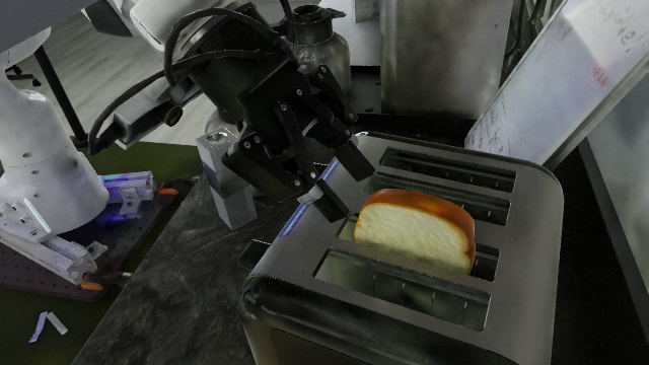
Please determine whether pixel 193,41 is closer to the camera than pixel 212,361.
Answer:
yes
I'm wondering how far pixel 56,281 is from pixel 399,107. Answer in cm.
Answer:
68.1 centimeters
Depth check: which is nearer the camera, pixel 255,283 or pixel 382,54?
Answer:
pixel 255,283
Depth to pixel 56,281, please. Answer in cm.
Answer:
77.1 centimeters
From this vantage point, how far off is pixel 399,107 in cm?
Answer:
83.1 centimeters
